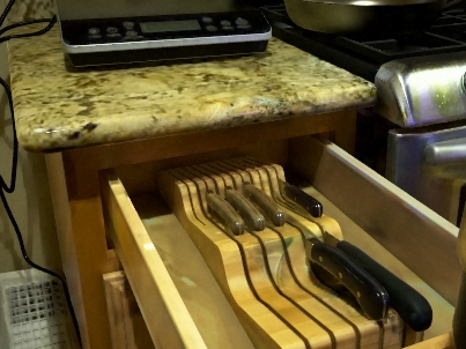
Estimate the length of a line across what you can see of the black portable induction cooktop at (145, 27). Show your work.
Physical span ≈ 29.1 cm
Endpoints: (59, 31), (269, 23)
Apparent span = √((269 - 59)² + (31 - 23)²) = 210 px
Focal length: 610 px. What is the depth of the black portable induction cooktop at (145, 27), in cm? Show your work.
Distance = focal length × physical span / apparent span = 610 × 29.1 / 210 = 84.5 cm
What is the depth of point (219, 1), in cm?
100.7
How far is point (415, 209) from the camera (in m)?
0.64
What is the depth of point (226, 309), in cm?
59.9
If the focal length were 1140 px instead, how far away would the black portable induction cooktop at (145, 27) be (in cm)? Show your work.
Distance = focal length × physical span / apparent span = 1140 × 29.1 / 210 = 158.0 cm
